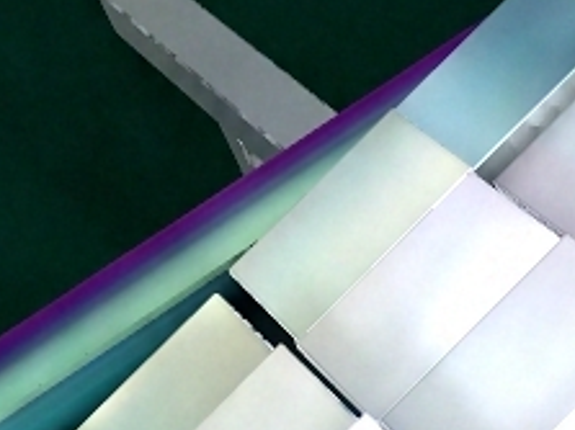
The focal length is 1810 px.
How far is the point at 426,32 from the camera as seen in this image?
1394 millimetres

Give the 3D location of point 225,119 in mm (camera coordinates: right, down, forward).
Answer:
(-38, -59, 1112)

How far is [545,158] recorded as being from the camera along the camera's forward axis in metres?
0.467

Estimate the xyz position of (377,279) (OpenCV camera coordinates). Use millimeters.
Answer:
(23, 16, 461)

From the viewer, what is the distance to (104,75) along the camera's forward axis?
4.180ft

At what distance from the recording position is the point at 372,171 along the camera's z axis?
0.488 m

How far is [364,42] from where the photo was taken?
4.494 feet

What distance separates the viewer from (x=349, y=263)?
18.55 inches

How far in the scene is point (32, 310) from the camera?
4.369ft

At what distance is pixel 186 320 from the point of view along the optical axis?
0.498m

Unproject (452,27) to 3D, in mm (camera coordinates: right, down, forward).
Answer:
(128, -146, 1404)

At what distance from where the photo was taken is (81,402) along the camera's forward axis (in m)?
0.493

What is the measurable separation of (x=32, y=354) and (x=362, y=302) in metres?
0.096
